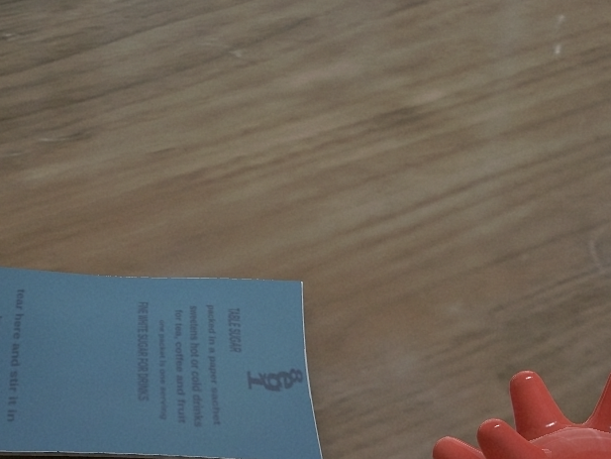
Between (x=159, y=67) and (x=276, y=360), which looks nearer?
(x=276, y=360)

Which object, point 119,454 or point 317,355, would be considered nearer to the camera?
point 119,454

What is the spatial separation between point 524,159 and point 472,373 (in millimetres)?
93

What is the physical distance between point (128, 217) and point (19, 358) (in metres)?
0.065

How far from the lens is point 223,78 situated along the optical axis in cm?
57.7

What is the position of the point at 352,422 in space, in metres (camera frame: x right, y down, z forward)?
(0.010, 0.043, 0.468)

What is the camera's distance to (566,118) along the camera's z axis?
1.904 ft

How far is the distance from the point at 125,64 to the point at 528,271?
13.0cm

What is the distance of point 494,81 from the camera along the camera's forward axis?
0.592m

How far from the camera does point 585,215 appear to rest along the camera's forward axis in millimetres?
544

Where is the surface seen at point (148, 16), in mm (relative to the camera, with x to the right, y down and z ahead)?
(-44, -60, 599)

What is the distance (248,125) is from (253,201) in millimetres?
35

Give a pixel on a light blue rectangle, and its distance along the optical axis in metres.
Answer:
[79,346], 0.471 metres

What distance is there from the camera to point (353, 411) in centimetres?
47.1

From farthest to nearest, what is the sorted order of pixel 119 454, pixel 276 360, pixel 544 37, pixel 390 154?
pixel 544 37, pixel 390 154, pixel 276 360, pixel 119 454

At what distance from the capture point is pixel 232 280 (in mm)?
501

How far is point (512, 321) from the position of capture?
50.4 centimetres

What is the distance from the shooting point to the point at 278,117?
0.564 meters
